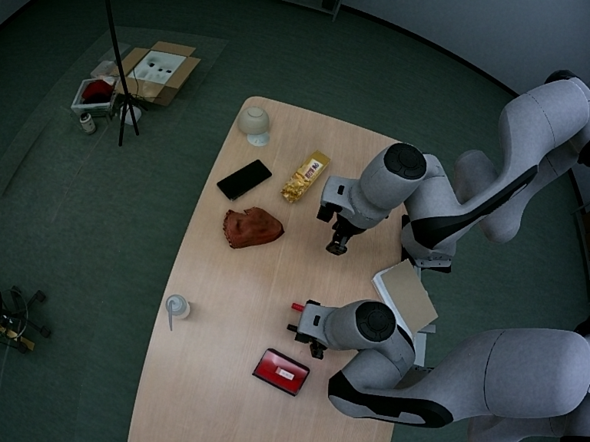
Which would the camera see as farther away: the notebook near <413, 311> or the spot at pixel <170, 80>?
Answer:
The spot at pixel <170, 80>
which of the golden snack package near <296, 183> and the spot at pixel <349, 213> does the camera see from farther away
Answer:
The golden snack package near <296, 183>
What's farther from the viewpoint: the spot at pixel <485, 365> or the black smartphone near <245, 175>?
Answer:
The black smartphone near <245, 175>
How far into the scene is the spot at pixel <439, 196>, counting from the camera?
Answer:
45.9 centimeters
The black smartphone near <245, 175> and the notebook near <413, 311>: distance?
Answer:
66.6 centimeters
which of the spot at pixel <343, 409> and the spot at pixel <265, 178> does the camera see from farther away
Answer:
The spot at pixel <265, 178>
